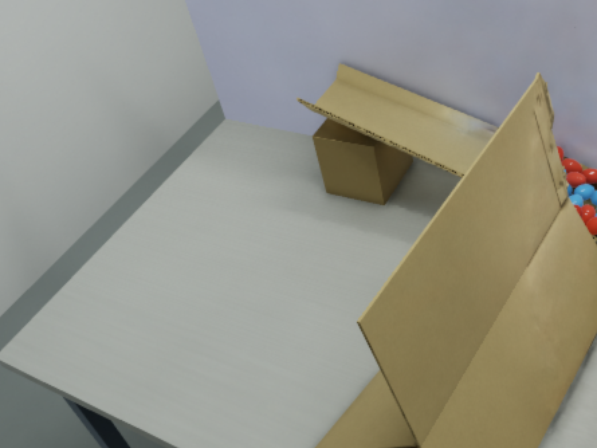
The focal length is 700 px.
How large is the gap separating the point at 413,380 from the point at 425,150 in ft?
1.99

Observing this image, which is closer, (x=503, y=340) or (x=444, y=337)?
(x=444, y=337)

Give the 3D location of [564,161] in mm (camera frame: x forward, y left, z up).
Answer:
(1277, -487, 115)

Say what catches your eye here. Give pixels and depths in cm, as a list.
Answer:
- cardboard sheet (436,126): 136.9 cm

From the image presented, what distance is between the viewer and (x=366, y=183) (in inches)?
55.90

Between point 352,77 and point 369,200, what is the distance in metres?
0.26

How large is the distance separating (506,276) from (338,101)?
1.933 ft

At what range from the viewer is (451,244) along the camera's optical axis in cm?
84.8

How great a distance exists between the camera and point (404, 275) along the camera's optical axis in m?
0.78

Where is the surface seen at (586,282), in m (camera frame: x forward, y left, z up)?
(1.103, -0.455, -0.092)

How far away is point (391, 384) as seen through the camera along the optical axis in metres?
0.79

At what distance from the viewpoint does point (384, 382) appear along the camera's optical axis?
3.493 feet

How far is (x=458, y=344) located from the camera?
89.0cm

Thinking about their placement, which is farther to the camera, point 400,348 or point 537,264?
point 537,264

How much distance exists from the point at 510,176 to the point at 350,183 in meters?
0.53

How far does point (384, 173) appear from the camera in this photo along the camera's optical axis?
55.38 inches

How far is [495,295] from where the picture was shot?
0.95m

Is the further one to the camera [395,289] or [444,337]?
[444,337]
